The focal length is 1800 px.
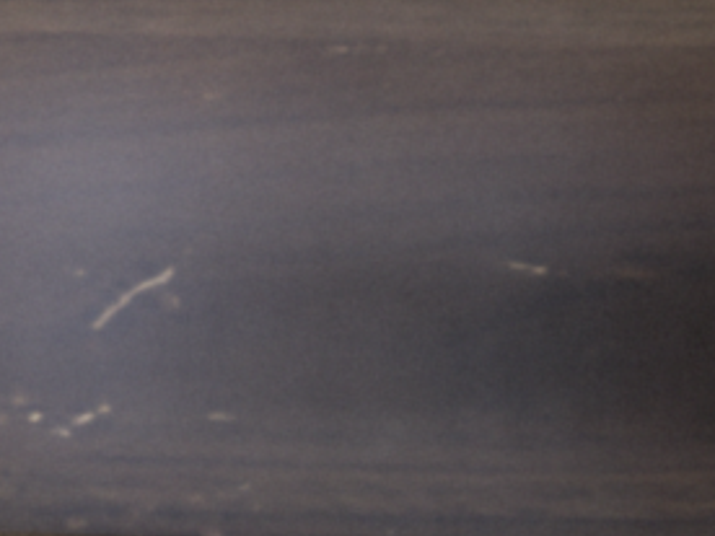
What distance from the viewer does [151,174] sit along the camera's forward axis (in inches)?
14.93

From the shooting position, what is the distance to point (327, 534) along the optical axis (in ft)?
1.25

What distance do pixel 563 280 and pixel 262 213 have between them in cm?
6.5

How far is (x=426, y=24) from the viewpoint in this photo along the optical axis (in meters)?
0.38

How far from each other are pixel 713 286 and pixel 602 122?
0.135 ft

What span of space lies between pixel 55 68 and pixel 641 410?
142mm

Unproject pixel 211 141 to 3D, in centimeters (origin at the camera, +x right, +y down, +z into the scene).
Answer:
(-3.1, -2.7, 37.8)

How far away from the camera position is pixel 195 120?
378 mm

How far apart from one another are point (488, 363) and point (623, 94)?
63mm

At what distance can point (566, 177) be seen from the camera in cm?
37.6

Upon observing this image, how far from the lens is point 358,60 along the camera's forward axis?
37.6 centimetres

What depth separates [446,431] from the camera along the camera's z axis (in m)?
0.38

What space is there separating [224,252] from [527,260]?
0.06 metres

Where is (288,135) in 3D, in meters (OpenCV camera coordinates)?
(-0.014, -0.028, 0.378)

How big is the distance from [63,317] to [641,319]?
121mm

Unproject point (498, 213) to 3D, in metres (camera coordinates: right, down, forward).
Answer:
(0.030, -0.011, 0.377)

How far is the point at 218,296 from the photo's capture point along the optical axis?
1.246ft

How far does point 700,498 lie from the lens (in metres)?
0.38
